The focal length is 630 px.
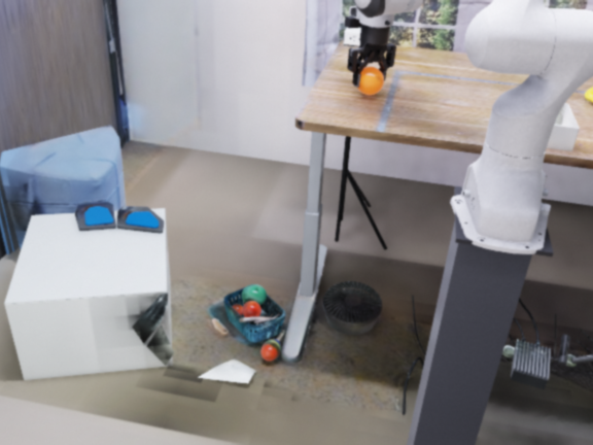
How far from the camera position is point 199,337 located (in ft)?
7.079

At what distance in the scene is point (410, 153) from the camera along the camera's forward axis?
311.5 centimetres

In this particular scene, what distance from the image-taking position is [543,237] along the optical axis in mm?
1161

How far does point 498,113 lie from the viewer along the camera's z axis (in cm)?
112.9

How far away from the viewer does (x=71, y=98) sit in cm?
278.7

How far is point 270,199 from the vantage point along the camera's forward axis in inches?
116.52

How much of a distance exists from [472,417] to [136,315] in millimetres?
1002

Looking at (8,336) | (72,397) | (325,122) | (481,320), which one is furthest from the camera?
(8,336)

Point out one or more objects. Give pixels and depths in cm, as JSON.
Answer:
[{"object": "white box", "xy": [62, 328], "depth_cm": 187.8}, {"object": "basket", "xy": [270, 322], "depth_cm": 211.3}]

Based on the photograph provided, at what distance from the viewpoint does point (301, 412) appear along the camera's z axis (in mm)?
1905

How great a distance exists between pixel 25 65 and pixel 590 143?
2.003 m

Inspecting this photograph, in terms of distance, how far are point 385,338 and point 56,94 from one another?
1.683m

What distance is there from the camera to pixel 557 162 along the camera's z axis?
1.493 meters

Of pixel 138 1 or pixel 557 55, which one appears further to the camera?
pixel 138 1

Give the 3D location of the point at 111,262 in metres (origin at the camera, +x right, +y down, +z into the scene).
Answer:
(-0.576, 0.124, 1.979)

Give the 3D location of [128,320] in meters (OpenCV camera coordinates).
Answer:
(-0.506, 0.296, 1.909)

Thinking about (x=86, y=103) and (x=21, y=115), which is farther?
(x=86, y=103)

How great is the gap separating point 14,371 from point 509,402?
154.8cm
